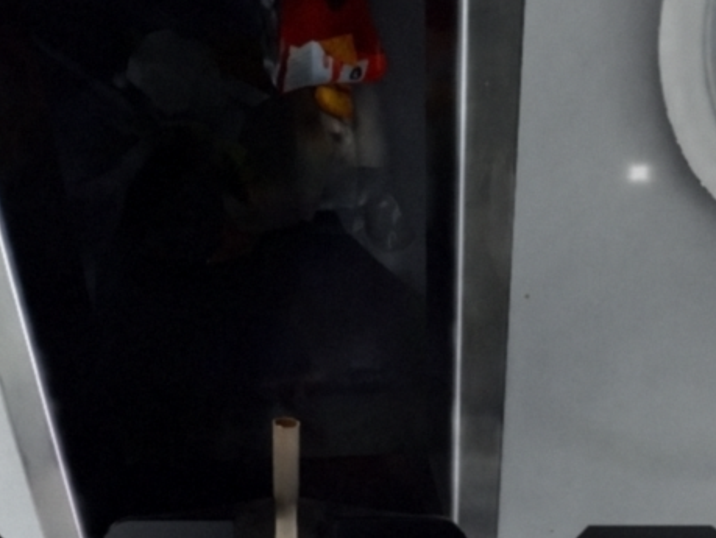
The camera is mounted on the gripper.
Operator: Depth of the spot at (584, 209) from the viewer, in m? A rough figure will do. Digits only.
Robot: 0.19
Operator: Determine the distance from the spot at (584, 209) to the spot at (28, 350). (in m) A rough figure will do. Digits only.
Robot: 0.20
Operator: If I'm looking through this camera, how far away is the spot at (28, 350), in m? A rough figure will do. Digits only.
Robot: 0.19
Operator: Looking at this photo, what's the depth of the spot at (245, 513), in m? A rough figure will do. Digits only.
Robot: 0.14
Operator: Which has the larger distance to the camera, the spot at (545, 77) or the spot at (576, 418)?
Robot: spot at (576, 418)
Operator: The spot at (97, 364) closer than the spot at (30, 317)? Reply YES or NO.
Robot: NO.
Operator: Could you work out the distance between the spot at (576, 418) and the spot at (97, 364), in m? A rough figure will do. Digits only.
Robot: 0.20
